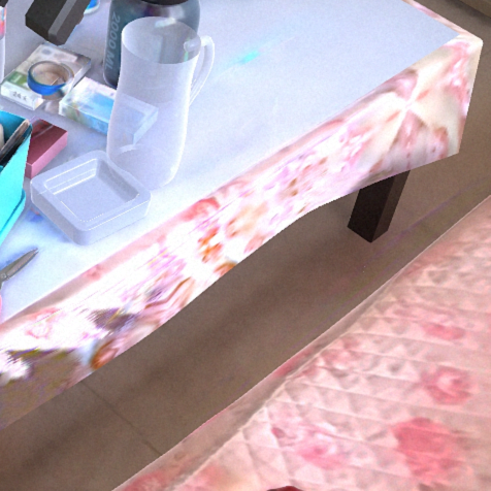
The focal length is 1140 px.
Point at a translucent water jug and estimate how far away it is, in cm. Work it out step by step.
Position in the image: (161, 105)
Endpoints: (126, 171), (176, 20)
Apparent span = sqrt((176 - 126)^2 + (171 - 20)^2) = 159 px
Physical span ≈ 20.6 cm
Depth = focal length * physical span / apparent span = 1140 * 20.6 / 159 = 147.7 cm
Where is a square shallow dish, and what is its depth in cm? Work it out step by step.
Position in the image: (83, 190)
Endpoints: (47, 217), (132, 175)
Apparent span = sqrt((132 - 47)^2 + (217 - 175)^2) = 95 px
Physical span ≈ 12.8 cm
Depth = focal length * physical span / apparent span = 1140 * 12.8 / 95 = 153.6 cm
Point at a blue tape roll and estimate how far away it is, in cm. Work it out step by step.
Position in the image: (43, 67)
Endpoints: (26, 79), (74, 79)
Apparent span = 74 - 26 = 48 px
Physical span ≈ 6.7 cm
Depth = focal length * physical span / apparent span = 1140 * 6.7 / 48 = 159.1 cm
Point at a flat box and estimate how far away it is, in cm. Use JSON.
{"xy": [17, 79], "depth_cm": 163.9}
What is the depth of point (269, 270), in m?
2.117
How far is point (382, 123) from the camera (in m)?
1.804
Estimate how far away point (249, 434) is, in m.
1.306
